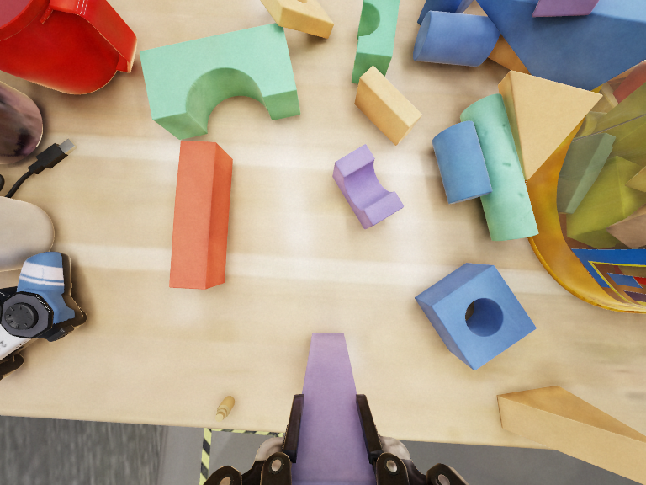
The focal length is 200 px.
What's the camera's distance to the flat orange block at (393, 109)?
about 201 mm
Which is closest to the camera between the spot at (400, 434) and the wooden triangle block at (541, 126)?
the wooden triangle block at (541, 126)
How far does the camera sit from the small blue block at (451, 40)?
about 209 mm
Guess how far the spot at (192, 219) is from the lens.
about 195 mm
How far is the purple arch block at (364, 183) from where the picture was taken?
about 215 mm
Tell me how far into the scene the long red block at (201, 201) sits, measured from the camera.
about 196 mm
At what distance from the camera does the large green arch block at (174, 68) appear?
about 201 mm
